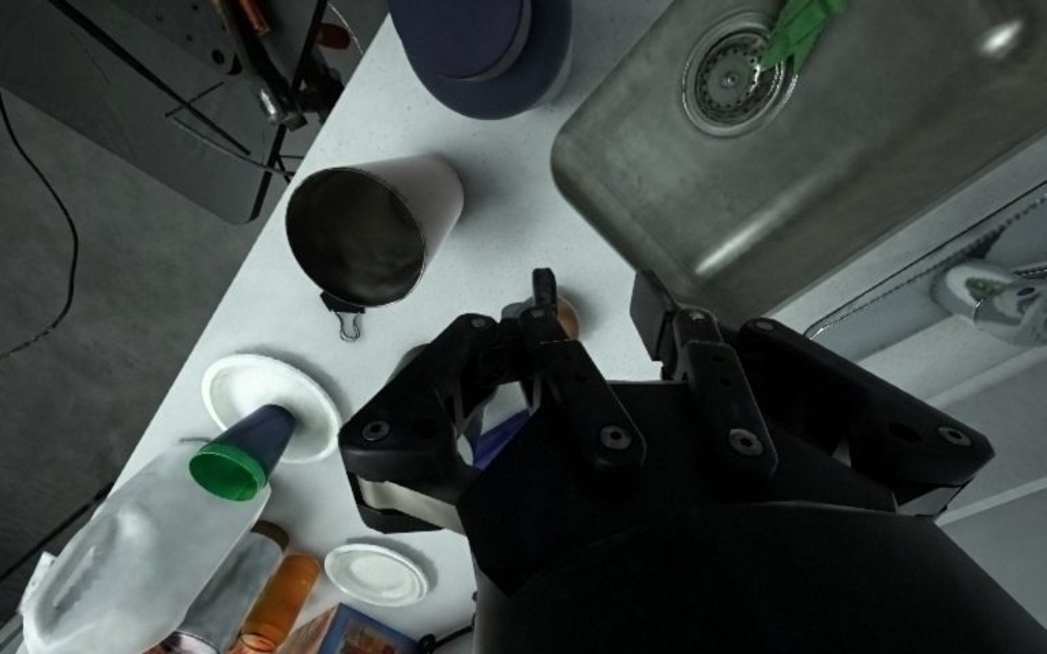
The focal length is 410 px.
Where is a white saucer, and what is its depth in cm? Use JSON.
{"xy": [400, 581], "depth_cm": 70.0}
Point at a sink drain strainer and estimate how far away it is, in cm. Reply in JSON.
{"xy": [724, 89], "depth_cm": 46.3}
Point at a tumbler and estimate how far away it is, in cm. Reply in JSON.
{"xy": [351, 236], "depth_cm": 31.1}
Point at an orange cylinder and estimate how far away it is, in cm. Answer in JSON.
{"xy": [297, 586], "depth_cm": 64.6}
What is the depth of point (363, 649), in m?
0.738
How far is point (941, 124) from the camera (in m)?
0.409
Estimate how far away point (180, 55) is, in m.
0.368
